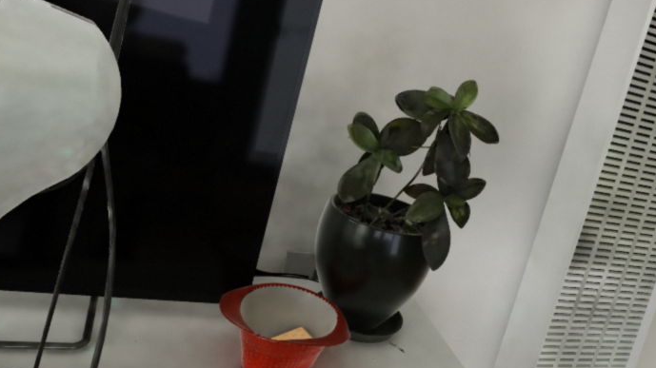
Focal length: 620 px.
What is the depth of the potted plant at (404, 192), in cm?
117.9
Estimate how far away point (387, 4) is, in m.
1.33
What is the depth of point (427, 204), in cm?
105.7
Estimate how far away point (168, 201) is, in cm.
101.4
